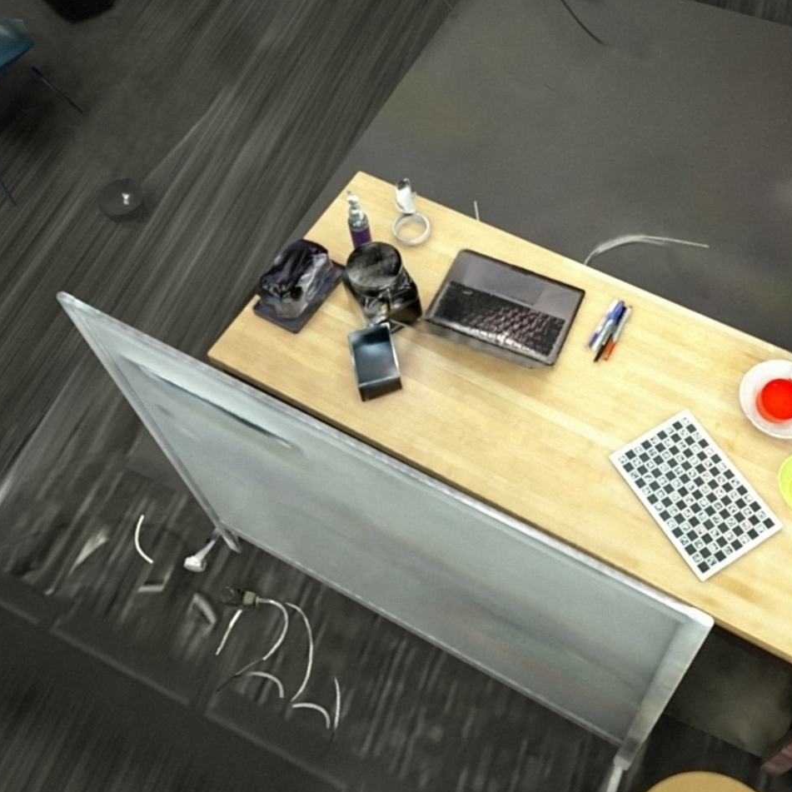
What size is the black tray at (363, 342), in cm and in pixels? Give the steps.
Physical span ≈ 15.3 cm
Opposite edges: (366, 327), (382, 397)
Span in the image = √((382 - 366)² + (397 - 327)²) = 72 px
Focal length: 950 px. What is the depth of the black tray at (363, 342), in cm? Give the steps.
Depth = focal length × physical span / span in the image = 950 × 15.3 / 72 = 201.9 cm
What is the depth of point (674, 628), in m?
1.446
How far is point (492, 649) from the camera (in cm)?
211.3
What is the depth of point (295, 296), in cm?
206.1
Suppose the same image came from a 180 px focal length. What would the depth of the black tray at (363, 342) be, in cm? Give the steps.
Depth = focal length × physical span / span in the image = 180 × 15.3 / 72 = 38.2 cm
